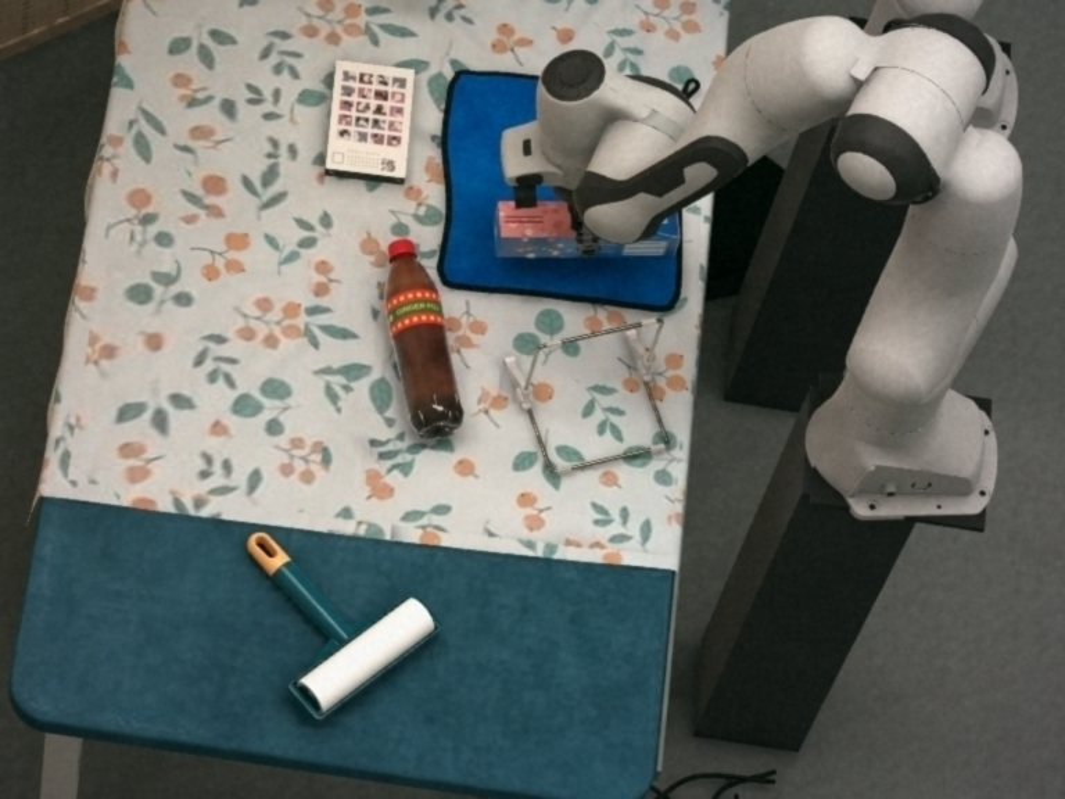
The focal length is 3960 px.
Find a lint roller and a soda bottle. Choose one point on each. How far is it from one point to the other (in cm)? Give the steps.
Lint roller: at (359, 660), depth ~ 429.8 cm
Soda bottle: at (425, 404), depth ~ 444.0 cm
Difference across the image ~ 28.6 cm
Depth difference = 444.0 - 429.8 = 14.2 cm
Distance = sqrt(difference across the image**2 + depth difference**2) = sqrt(28.6**2 + 14.2**2) = 31.9 cm
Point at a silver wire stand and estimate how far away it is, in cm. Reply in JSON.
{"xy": [646, 371], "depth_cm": 454.5}
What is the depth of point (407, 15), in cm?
475.1
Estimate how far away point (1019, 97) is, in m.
5.695
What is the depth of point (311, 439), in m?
4.468
